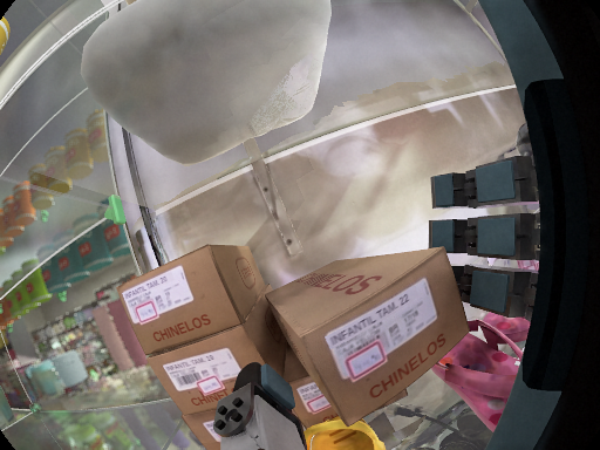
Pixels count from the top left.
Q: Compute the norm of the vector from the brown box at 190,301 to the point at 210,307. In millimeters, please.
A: I get 16 mm.
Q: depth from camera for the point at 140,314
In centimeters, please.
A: Somewhere near 16.1 cm.
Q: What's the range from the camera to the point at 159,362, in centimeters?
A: Close to 15.8 cm.
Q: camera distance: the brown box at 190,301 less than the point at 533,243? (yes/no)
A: no
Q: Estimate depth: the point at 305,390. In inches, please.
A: It's about 6.7 in away.
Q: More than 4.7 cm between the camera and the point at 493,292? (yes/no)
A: yes
